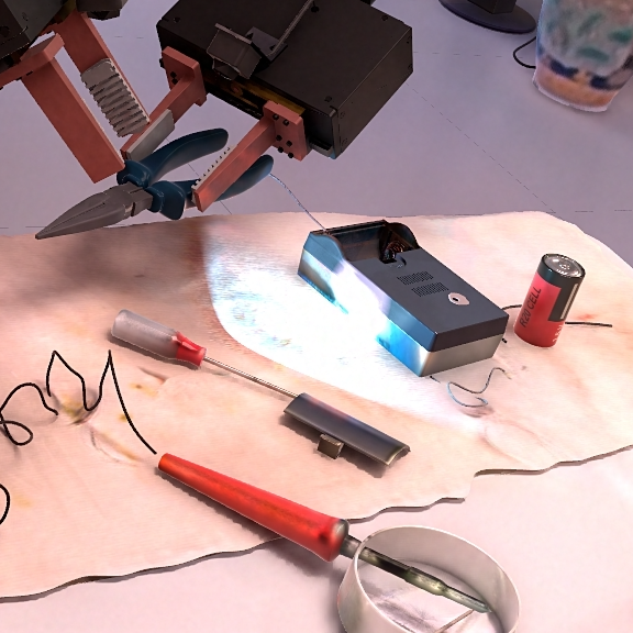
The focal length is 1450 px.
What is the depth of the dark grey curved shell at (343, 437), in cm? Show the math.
True size ≈ 6.9 cm
Edges: (285, 408), (391, 462)
Size in the image = √((391 - 285)² + (462 - 408)²) = 119 px
Depth = focal length · true size / size in the image = 1450 · 6.9 / 119 = 84.1 cm
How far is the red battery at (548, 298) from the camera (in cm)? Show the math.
True size ≈ 6.4 cm
Edges: (530, 343), (567, 257)
Size in the image = √((567 - 530)² + (343 - 257)²) = 94 px
Depth = focal length · true size / size in the image = 1450 · 6.4 / 94 = 98.7 cm
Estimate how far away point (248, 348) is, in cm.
89.0
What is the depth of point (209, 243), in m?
0.987
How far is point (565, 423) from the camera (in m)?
0.921
